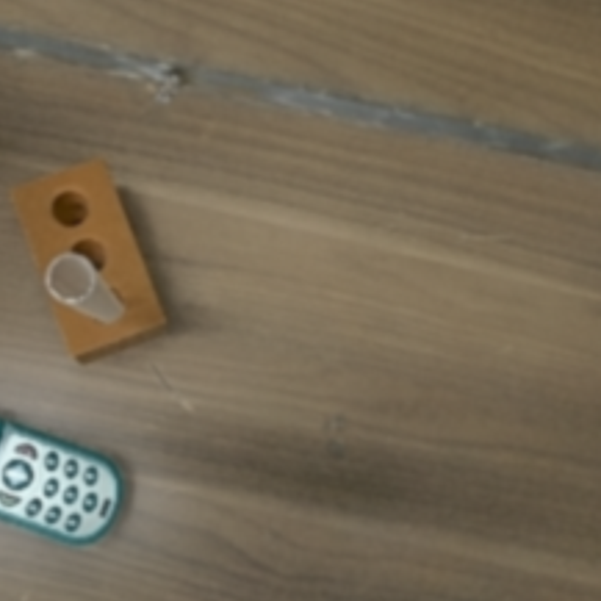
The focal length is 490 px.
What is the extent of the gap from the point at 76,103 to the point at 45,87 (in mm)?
22

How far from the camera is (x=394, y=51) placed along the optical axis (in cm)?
38.3

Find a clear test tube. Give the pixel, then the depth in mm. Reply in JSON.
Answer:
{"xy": [95, 283], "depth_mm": 138}

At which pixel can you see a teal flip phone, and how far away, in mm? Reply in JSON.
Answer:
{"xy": [56, 474], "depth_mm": 231}

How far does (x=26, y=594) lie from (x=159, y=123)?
299 millimetres

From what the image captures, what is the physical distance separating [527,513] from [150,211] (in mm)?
295

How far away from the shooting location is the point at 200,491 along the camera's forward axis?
271mm

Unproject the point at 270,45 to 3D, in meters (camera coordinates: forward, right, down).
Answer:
(0.357, -0.034, -0.160)

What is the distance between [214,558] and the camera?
0.867ft

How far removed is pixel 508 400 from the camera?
0.347 m

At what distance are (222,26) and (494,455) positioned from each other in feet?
1.056

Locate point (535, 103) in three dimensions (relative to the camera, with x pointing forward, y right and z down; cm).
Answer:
(40.5, 13.3, -11.9)

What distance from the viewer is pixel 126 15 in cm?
33.1

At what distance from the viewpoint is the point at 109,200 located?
0.847 feet

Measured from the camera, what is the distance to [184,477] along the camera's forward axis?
0.886 feet

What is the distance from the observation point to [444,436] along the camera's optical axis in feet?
1.076
